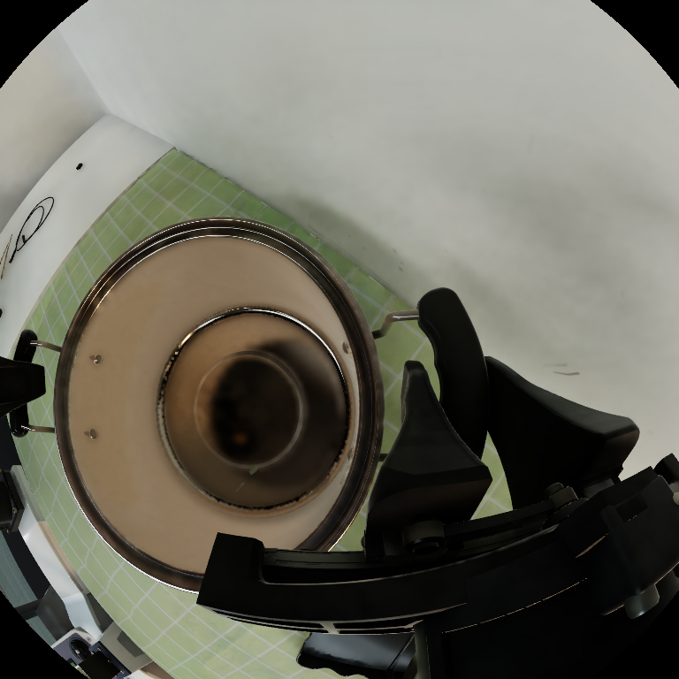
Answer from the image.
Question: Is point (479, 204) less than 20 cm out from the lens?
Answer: yep

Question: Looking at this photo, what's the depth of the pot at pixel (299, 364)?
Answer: approx. 26.2 cm

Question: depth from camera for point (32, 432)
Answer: approx. 25.1 cm

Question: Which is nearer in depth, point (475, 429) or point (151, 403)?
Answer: point (475, 429)

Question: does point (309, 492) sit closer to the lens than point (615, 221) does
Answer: nope

